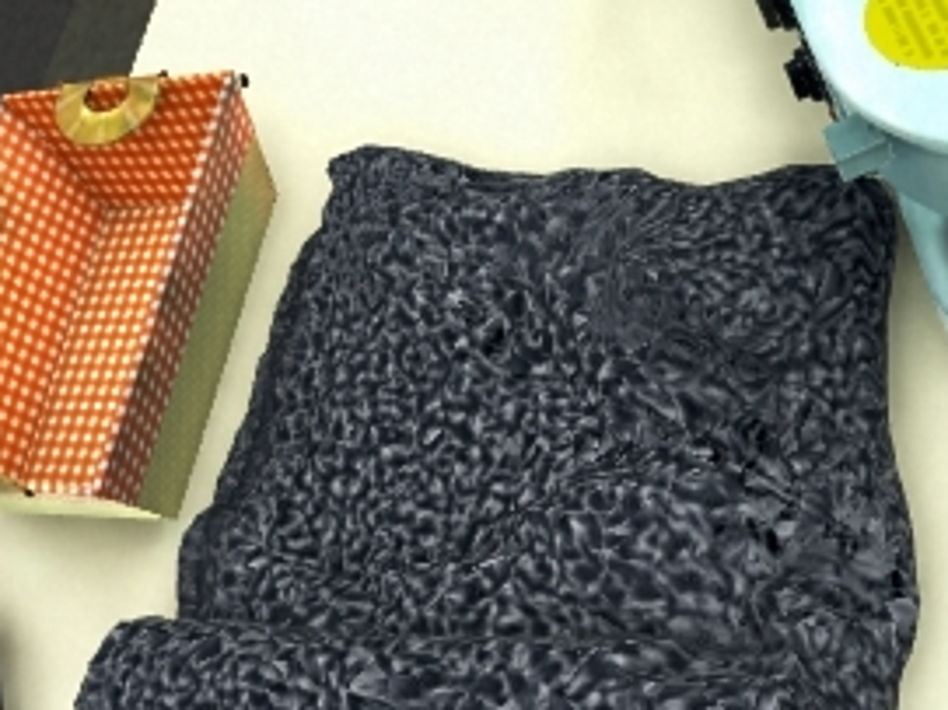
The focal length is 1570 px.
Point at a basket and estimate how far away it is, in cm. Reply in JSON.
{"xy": [61, 250], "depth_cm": 102.3}
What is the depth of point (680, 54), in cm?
89.2
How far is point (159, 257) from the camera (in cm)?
101.1
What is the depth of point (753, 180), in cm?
78.9
